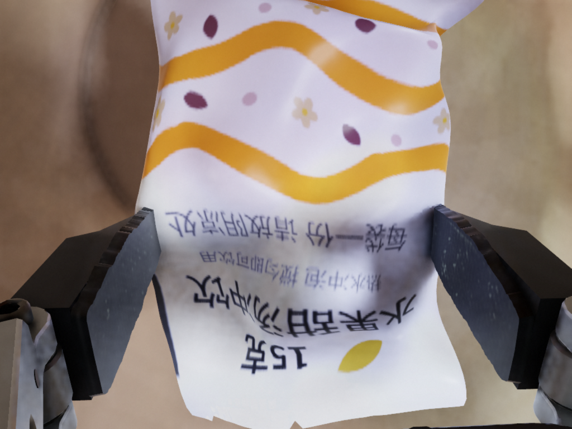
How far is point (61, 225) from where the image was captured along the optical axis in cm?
21.3

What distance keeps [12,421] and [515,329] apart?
2.98 inches

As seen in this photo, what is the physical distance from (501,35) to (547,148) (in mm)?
49

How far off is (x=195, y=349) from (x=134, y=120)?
0.16 metres

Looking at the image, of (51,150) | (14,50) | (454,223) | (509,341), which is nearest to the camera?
(509,341)

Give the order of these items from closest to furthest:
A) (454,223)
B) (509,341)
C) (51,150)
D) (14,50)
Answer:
1. (509,341)
2. (454,223)
3. (14,50)
4. (51,150)

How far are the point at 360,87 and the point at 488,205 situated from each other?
0.389 ft

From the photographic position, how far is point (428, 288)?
0.13 metres

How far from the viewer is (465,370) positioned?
17.7 centimetres

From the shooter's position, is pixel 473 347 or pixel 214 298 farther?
pixel 473 347

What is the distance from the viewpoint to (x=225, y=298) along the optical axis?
130 millimetres

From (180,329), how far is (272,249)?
1.58 inches

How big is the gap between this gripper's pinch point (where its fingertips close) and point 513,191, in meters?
0.11

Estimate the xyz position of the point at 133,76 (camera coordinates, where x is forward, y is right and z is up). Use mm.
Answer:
(245, -82, 74)

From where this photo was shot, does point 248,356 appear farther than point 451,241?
Yes

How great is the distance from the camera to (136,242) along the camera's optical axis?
4.01 inches

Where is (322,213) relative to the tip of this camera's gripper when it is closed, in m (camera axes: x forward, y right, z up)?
(-0.027, 0.007, -0.002)

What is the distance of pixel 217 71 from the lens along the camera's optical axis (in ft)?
0.37

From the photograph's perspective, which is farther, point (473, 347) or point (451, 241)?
point (473, 347)

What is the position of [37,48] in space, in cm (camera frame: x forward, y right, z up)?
(18.9, -10.3, 6.9)

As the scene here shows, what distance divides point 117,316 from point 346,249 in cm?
5.3

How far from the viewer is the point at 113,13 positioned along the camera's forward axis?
0.763 feet

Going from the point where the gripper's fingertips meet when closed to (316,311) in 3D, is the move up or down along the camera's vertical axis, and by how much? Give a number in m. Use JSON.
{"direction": "down", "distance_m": 0.026}

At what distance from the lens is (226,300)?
0.427ft

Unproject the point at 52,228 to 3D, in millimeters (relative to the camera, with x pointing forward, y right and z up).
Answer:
(206, -106, -6)

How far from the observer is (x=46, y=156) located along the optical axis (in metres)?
0.21

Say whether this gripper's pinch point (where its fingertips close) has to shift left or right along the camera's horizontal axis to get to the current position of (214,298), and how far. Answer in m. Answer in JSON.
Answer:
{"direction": "left", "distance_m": 0.023}
